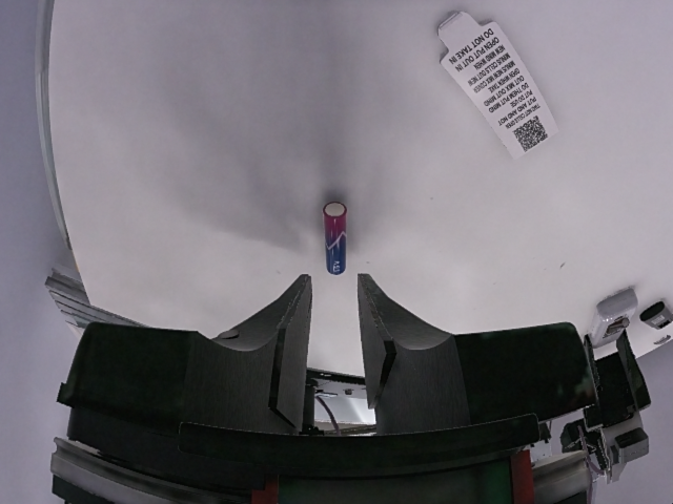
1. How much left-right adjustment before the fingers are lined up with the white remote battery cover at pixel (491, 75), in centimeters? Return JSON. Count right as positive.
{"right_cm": 5.1}
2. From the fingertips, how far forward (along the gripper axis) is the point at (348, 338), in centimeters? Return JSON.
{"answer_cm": 1.8}
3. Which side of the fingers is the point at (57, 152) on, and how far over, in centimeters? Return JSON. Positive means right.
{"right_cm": -13.4}
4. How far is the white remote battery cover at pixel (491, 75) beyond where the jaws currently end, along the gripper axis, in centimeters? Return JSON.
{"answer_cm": 1.7}
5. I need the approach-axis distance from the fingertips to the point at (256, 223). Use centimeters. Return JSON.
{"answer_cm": 1.9}
